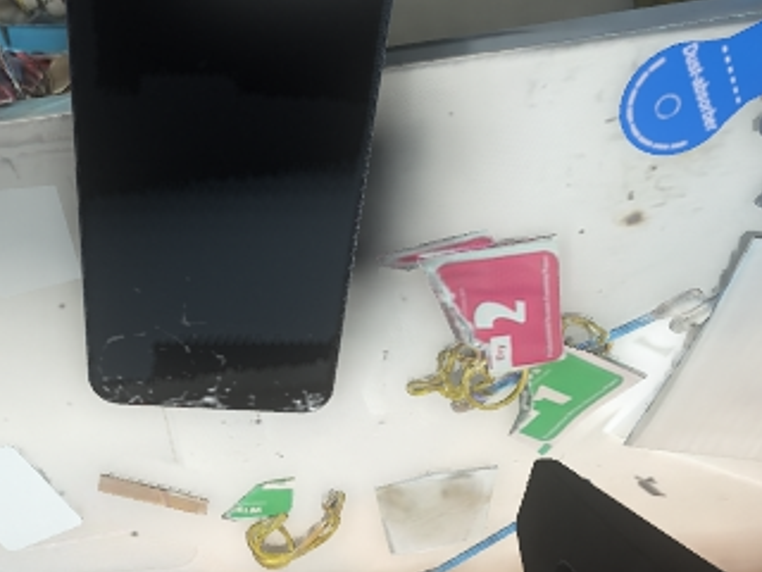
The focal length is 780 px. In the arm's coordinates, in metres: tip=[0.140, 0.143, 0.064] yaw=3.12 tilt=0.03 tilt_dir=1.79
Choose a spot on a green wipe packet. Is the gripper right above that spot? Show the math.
Green wipe packet: pixel (594, 380)
Where the gripper would land: (239, 184)
Gap right in the image ≈ 0.114 m
Gap up in the image ≈ -0.063 m
Image right, in the arm's axes = (cos(yaw), sin(yaw)) = (cos(3.12), sin(3.12)) = (-1.000, 0.022)
Image up, in the arm's axes = (-sin(yaw), cos(yaw)) = (-0.022, -1.000)
Move = gap right × image right + gap up × image up = 0.114 × (-1.000, 0.022) + (-0.063) × (-0.022, -1.000) = (-0.113, 0.066) m
Goal = tip + move = (0.140, 0.143) + (-0.113, 0.066) = (0.027, 0.209) m
Length of the move = √((-0.113)² + 0.066²) = 0.131 m
Lined up (within 0.02 m)? 0.131 ≥ 0.02, so no
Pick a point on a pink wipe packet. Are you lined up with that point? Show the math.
Pink wipe packet: pixel (508, 318)
Where the gripper would land: (239, 184)
Gap right in the image ≈ 0.080 m
Gap up in the image ≈ -0.038 m
Image right, in the arm's axes = (cos(yaw), sin(yaw)) = (cos(3.12), sin(3.12)) = (-1.000, 0.022)
Image up, in the arm's axes = (-sin(yaw), cos(yaw)) = (-0.022, -1.000)
Move = gap right × image right + gap up × image up = 0.080 × (-1.000, 0.022) + (-0.038) × (-0.022, -1.000) = (-0.079, 0.040) m
Goal = tip + move = (0.140, 0.143) + (-0.079, 0.040) = (0.061, 0.183) m
Length of the move = √((-0.079)² + 0.040²) = 0.089 m
Lined up (within 0.02 m)? 0.089 ≥ 0.02, so no
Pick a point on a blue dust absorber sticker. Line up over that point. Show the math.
Blue dust absorber sticker: pixel (677, 108)
Where the gripper would land: (239, 184)
Gap right in the image ≈ 0.112 m
Gap up in the image ≈ 0.024 m
Image right, in the arm's axes = (cos(yaw), sin(yaw)) = (cos(3.12), sin(3.12)) = (-1.000, 0.022)
Image up, in the arm's axes = (-sin(yaw), cos(yaw)) = (-0.022, -1.000)
Move = gap right × image right + gap up × image up = 0.112 × (-1.000, 0.022) + 0.024 × (-0.022, -1.000) = (-0.113, -0.022) m
Goal = tip + move = (0.140, 0.143) + (-0.113, -0.022) = (0.027, 0.121) m
Length of the move = √((-0.113)² + (-0.022)²) = 0.115 m
Lined up already (within 0.02 m)? 0.115 ≥ 0.02, so no
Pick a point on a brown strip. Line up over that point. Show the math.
Brown strip: pixel (194, 501)
Where the gripper would land: (239, 184)
Gap right in the image ≈ -0.011 m
Gap up in the image ≈ -0.125 m
Image right, in the arm's axes = (cos(yaw), sin(yaw)) = (cos(3.12), sin(3.12)) = (-1.000, 0.022)
Image up, in the arm's axes = (-sin(yaw), cos(yaw)) = (-0.022, -1.000)
Move = gap right × image right + gap up × image up = -0.011 × (-1.000, 0.022) + (-0.125) × (-0.022, -1.000) = (0.014, 0.125) m
Goal = tip + move = (0.140, 0.143) + (0.014, 0.125) = (0.154, 0.268) m
Length of the move = √(0.014² + 0.125²) = 0.126 m
Lined up already (within 0.02 m)? 0.126 ≥ 0.02, so no
